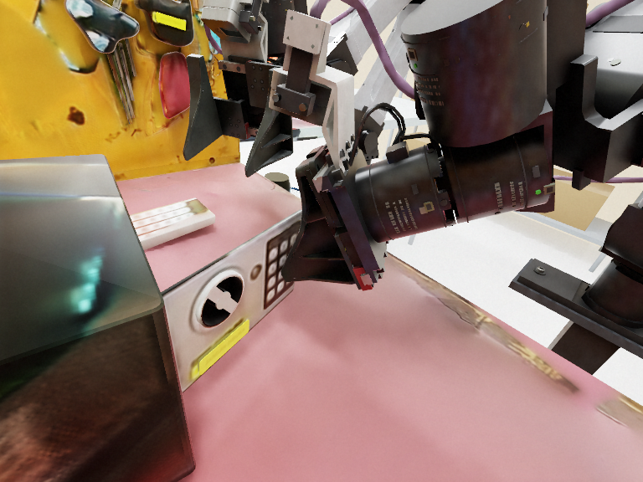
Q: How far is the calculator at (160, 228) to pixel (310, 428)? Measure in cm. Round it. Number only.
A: 33
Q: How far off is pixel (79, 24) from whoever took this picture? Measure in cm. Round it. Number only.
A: 42
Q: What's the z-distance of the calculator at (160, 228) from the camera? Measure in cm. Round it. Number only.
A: 43
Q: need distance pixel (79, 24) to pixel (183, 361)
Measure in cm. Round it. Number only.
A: 49
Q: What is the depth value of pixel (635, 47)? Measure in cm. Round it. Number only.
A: 16
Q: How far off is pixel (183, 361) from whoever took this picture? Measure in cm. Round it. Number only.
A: 21
